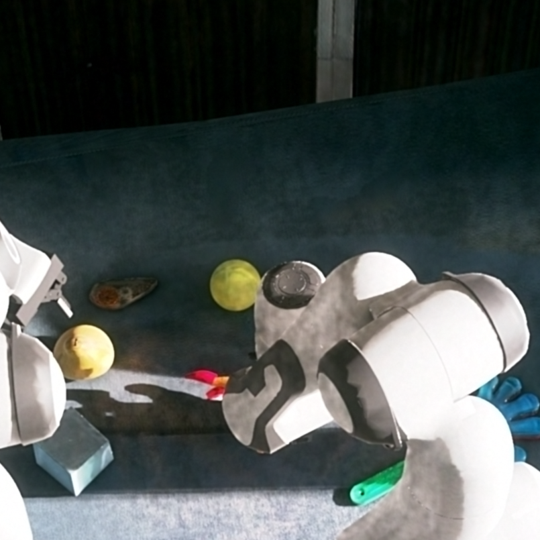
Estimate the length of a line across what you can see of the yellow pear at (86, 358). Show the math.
Real size ≈ 6.9 cm
Opposite edges: (70, 328), (95, 376)
Size in the image = √((95 − 70)² + (376 − 328)²) = 54 px
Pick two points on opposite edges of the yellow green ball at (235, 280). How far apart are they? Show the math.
Real size ≈ 6.5 cm
Opposite edges: (227, 309), (241, 260)
Size in the image = √((241 − 227)² + (309 − 260)²) = 51 px
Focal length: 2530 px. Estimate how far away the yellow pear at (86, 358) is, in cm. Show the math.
Distance = focal length × real size ÷ size in the image = 2530 × 6.9 ÷ 54 = 323.3 cm
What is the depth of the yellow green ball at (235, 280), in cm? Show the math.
Distance = focal length × real size ÷ size in the image = 2530 × 6.5 ÷ 51 = 322.5 cm
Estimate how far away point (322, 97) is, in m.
3.617
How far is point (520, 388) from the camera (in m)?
3.211
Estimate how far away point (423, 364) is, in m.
2.459
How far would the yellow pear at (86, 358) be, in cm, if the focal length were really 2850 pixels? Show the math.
Distance = focal length × real size ÷ size in the image = 2850 × 6.9 ÷ 54 = 364.2 cm
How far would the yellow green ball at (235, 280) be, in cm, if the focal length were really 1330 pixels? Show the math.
Distance = focal length × real size ÷ size in the image = 1330 × 6.5 ÷ 51 = 169.5 cm
